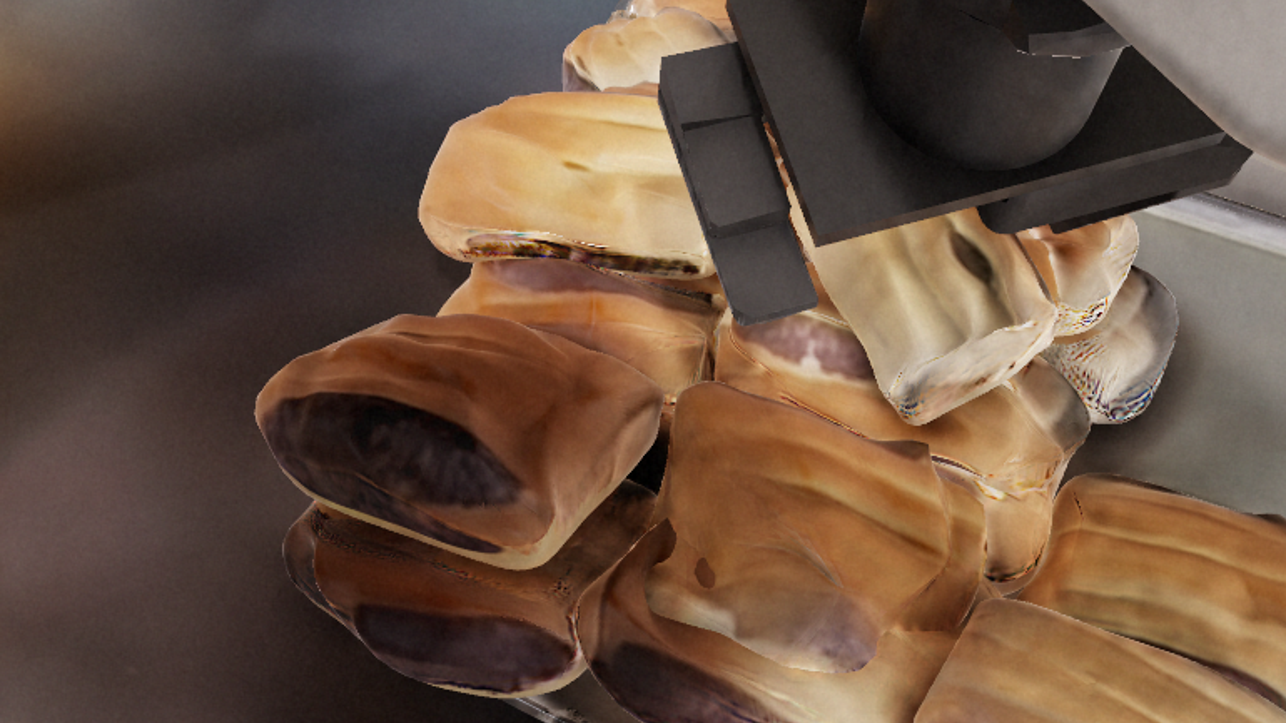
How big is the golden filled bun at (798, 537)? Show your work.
True size ≈ 10.5 cm
Edges: (658, 496), (976, 590)
Size in the image = sqrt((976 - 658)^2 + (590 - 496)^2) = 332 px
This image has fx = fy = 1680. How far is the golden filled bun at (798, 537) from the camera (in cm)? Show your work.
Distance = focal length * true size / size in the image = 1680 * 10.5 / 332 = 53.1 cm
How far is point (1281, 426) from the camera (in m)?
0.61
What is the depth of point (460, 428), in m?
0.49
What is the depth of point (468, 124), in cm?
58.4
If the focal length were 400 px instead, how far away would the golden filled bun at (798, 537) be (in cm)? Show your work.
Distance = focal length * true size / size in the image = 400 * 10.5 / 332 = 12.7 cm
